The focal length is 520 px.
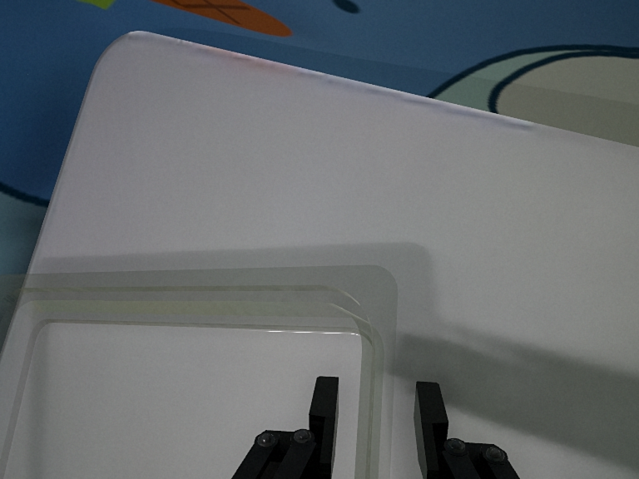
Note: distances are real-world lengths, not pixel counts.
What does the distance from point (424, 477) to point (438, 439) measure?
0.054ft

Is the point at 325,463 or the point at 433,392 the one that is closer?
the point at 325,463

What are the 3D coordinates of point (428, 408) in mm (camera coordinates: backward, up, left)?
(-159, -51, -33)

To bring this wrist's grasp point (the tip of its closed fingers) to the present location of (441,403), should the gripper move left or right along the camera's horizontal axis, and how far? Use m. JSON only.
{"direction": "right", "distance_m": 0.018}

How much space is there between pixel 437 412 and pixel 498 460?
0.023 m

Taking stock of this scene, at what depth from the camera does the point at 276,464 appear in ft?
0.474

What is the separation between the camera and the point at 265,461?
0.140m

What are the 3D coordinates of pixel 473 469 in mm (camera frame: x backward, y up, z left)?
(-138, -60, -40)

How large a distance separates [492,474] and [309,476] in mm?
48

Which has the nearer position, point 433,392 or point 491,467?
point 491,467

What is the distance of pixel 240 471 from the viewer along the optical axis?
0.137 metres

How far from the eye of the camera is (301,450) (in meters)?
0.143

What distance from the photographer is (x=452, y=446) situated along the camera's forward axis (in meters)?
0.144

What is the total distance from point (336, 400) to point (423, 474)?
33mm

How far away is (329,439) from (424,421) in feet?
0.095

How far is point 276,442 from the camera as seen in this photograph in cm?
14.6

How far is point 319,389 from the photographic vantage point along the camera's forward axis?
0.550 feet

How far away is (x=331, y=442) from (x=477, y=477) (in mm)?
39

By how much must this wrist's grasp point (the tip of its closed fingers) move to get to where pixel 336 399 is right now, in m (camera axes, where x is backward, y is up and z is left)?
(0.012, 0.004, 0.014)

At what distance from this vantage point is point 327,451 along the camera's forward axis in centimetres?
14.3

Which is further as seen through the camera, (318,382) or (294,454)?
(318,382)

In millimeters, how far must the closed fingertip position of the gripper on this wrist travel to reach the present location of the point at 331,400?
20

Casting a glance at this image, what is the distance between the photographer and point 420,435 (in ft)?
0.508

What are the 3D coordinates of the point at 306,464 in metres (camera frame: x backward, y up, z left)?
(-0.139, -0.060, 0.003)
